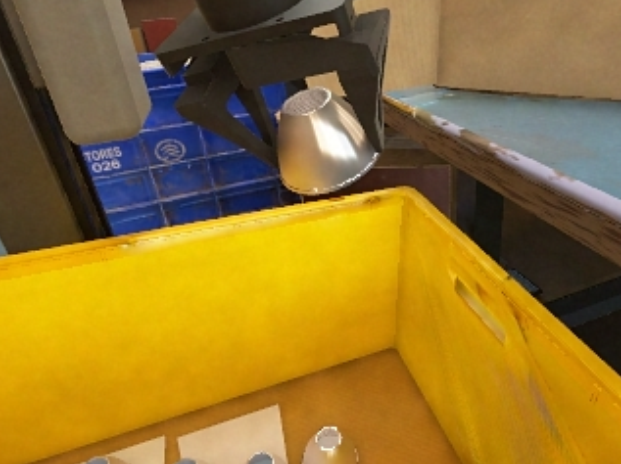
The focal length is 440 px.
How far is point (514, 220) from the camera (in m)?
0.909
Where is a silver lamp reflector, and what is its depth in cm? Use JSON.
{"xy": [330, 124], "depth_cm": 25.7}
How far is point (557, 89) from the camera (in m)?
0.515
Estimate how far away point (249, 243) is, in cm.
53.8
